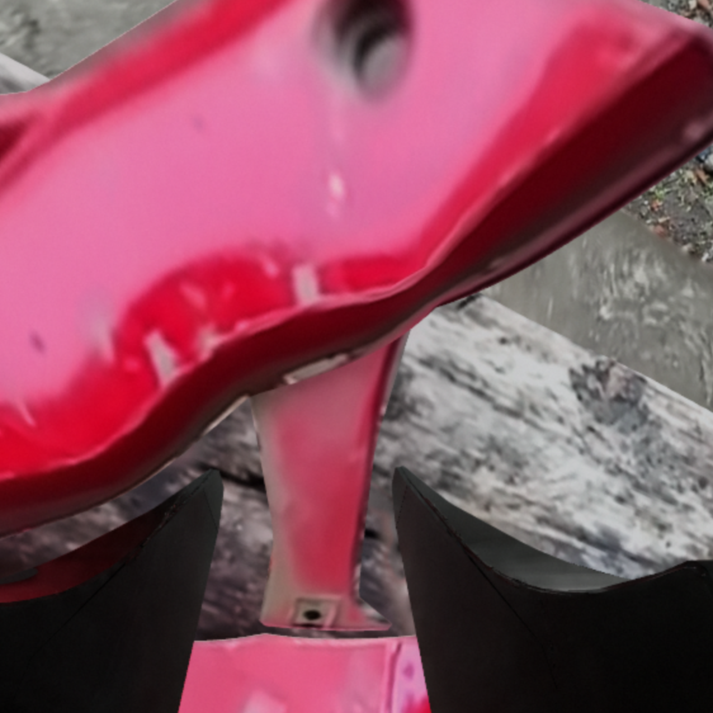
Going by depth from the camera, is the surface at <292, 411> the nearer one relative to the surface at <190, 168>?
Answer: No
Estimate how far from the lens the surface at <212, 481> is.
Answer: 13.1 cm
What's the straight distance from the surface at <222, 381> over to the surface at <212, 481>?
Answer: 3.2 cm
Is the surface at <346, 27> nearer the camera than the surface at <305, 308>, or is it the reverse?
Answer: The surface at <346, 27>
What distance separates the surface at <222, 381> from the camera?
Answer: 12.1 cm
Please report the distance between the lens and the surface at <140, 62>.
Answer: 9.8 cm
